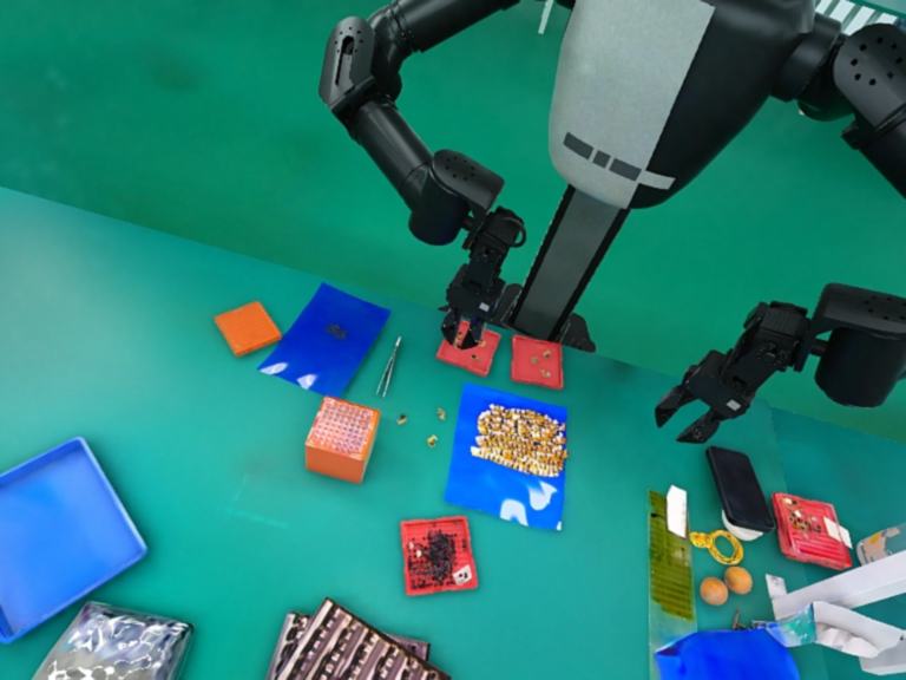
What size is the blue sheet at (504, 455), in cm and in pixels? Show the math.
Real span ≈ 19.2 cm
Edge pixels: (453, 446), (564, 466)
Apparent span = √((564 - 453)² + (466 - 446)²) = 113 px
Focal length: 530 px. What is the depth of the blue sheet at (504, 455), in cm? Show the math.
Depth = focal length · real span / apparent span = 530 · 19.2 / 113 = 90.1 cm
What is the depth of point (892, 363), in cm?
57.2
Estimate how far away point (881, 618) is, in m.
0.842
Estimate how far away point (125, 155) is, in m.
2.204
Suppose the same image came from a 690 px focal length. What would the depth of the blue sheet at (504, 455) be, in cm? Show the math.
Depth = focal length · real span / apparent span = 690 · 19.2 / 113 = 117.2 cm
